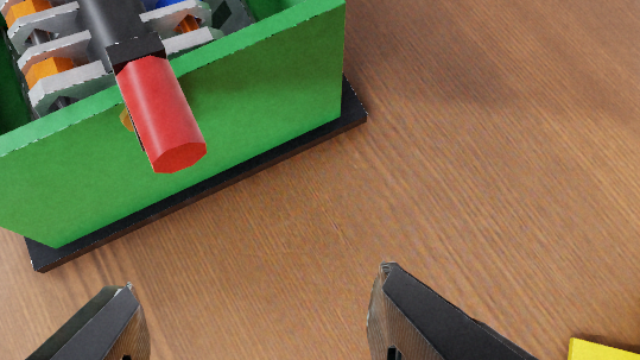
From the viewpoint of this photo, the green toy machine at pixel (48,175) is 8 inches away.
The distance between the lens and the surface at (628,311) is 11 inches.
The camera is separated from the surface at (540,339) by 11 inches.
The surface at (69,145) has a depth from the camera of 8 inches.
